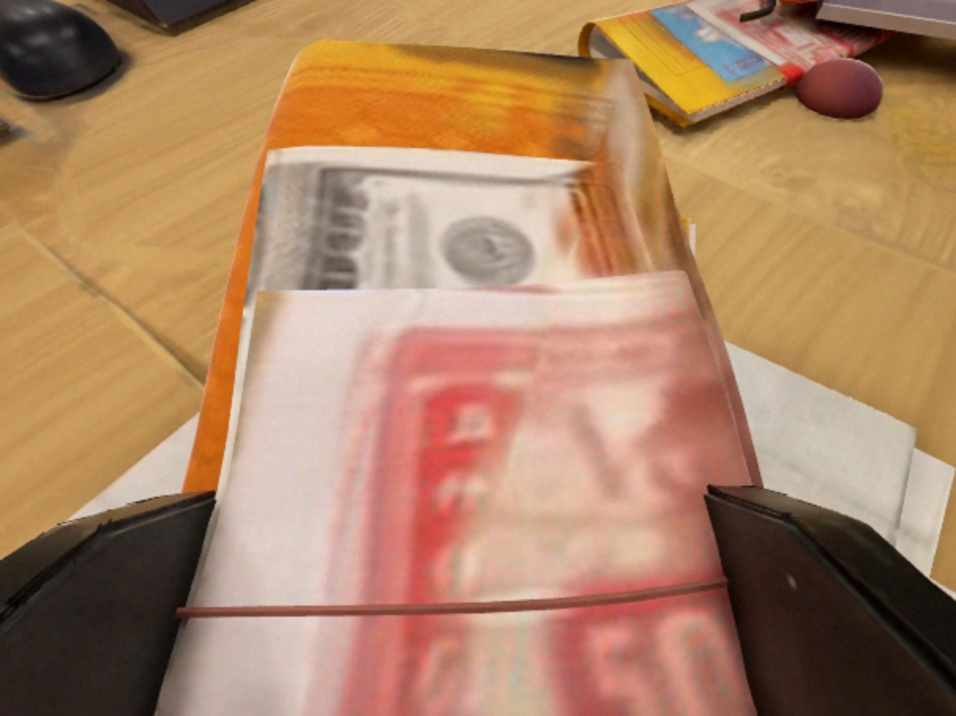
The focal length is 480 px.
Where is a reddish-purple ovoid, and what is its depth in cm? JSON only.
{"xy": [832, 84], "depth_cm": 22.4}
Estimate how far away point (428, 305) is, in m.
0.080
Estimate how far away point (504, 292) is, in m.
0.083
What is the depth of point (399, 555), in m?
0.061
